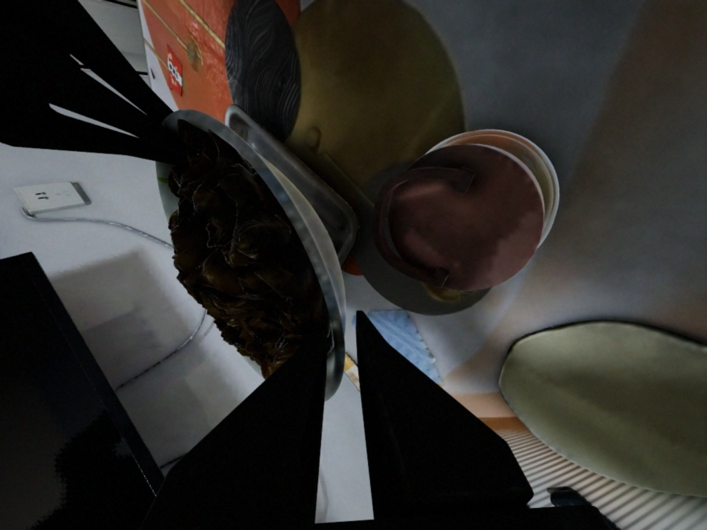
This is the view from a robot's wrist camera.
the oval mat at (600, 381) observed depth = 21.7 centimeters
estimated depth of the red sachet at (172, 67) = 44.9 centimeters
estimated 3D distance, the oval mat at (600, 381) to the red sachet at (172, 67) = 78.1 centimeters
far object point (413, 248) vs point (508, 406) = Point (508, 406)
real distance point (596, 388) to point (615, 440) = 6.2 centimeters
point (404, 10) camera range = 19.9 centimeters
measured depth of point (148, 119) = 11.1 centimeters
